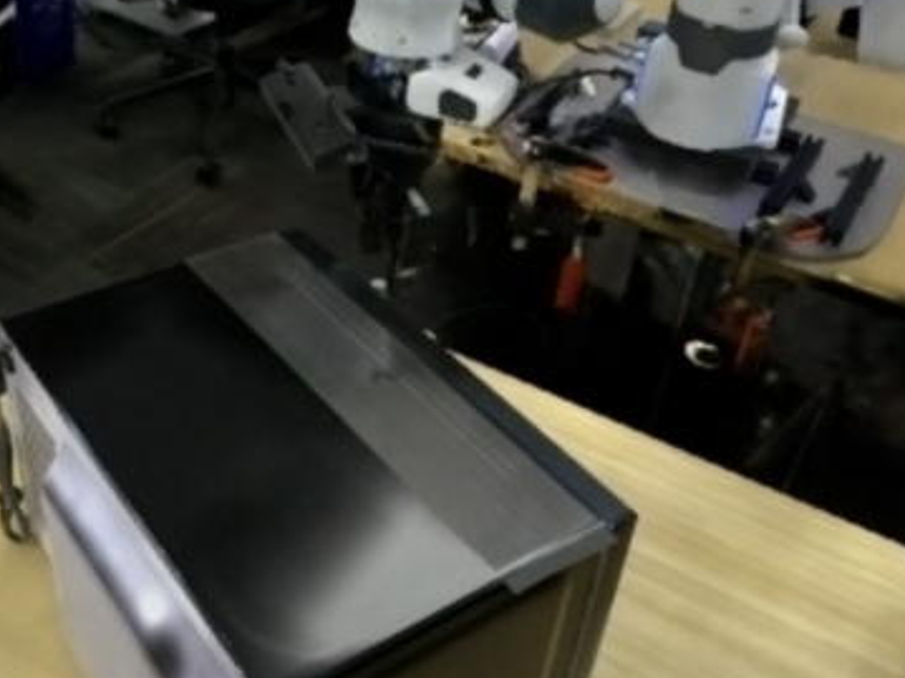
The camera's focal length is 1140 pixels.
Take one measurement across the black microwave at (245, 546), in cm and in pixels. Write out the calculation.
Physical span ≈ 38.7 cm
Edges: (71, 647), (502, 398)
Span in the image = √((502 − 71)² + (647 − 398)²) = 498 px
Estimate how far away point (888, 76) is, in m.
1.61
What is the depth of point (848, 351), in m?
2.47
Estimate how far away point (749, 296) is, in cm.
125.9
